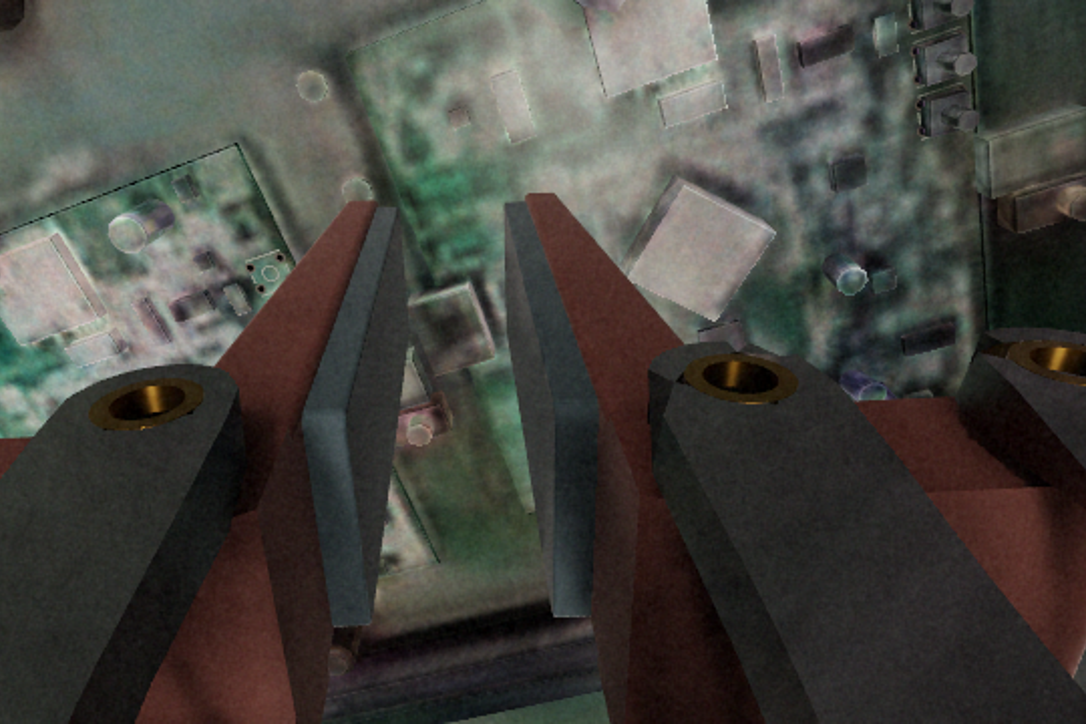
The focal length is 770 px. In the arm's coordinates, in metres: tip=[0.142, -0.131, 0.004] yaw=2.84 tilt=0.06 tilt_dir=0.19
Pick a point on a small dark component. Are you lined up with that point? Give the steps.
Small dark component: at (938, 109)
Spot straight below the gripper: (463, 210)
Offset right in the picture ~ 0.077 m
Offset up in the picture ~ 0.016 m
Picture right, in the arm's axes = (cos(yaw), sin(yaw)) = (cos(2.84), sin(2.84)) = (-0.955, 0.297)
Picture up, in the arm's axes = (-sin(yaw), cos(yaw)) = (-0.297, -0.955)
Move = offset right * picture right + offset up * picture up = 0.077 * (-0.955, 0.297) + 0.016 * (-0.297, -0.955) = (-0.078, 0.008) m
Goal = tip + move = (0.142, -0.131) + (-0.078, 0.008) = (0.064, -0.123) m
Length of the move = sqrt((-0.078)**2 + 0.008**2) = 0.078 m
Lined up (within 0.02 m)? 0.078 >= 0.02, so no
